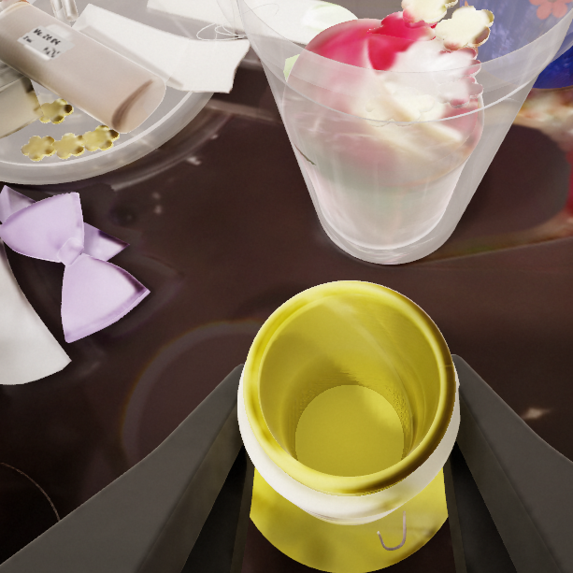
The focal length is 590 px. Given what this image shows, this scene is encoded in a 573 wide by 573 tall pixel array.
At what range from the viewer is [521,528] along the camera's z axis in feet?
0.21

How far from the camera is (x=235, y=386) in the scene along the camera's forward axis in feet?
0.34

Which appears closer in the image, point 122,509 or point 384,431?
point 122,509

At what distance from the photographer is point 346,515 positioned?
0.09 metres

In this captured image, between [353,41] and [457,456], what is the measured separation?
3.95 inches

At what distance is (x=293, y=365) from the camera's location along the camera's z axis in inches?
4.26

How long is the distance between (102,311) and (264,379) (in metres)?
0.10

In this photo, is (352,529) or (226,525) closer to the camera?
(226,525)

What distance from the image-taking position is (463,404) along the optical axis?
0.289 feet

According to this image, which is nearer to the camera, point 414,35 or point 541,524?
point 541,524

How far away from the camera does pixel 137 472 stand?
7.8cm

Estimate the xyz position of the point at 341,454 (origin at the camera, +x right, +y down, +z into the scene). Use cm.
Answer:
(1.4, 3.9, 14.0)

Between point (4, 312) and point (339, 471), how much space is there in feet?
0.37

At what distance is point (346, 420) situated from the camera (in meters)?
0.14

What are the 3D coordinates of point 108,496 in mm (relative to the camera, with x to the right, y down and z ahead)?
(-20, 24, 73)

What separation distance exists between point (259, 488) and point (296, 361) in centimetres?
4.8

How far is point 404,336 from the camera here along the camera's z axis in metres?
0.10
